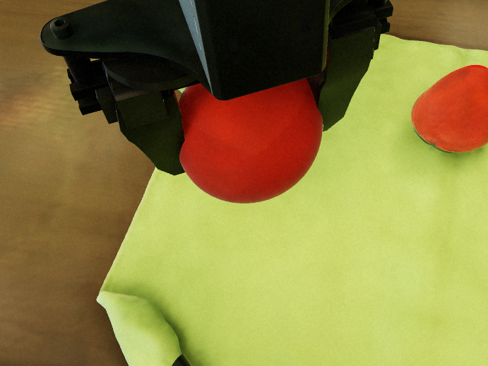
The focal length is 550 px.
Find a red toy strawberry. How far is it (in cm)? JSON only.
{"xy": [450, 112], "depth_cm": 25.7}
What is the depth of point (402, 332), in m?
0.232
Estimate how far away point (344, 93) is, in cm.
18.3
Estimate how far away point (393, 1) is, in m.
0.353
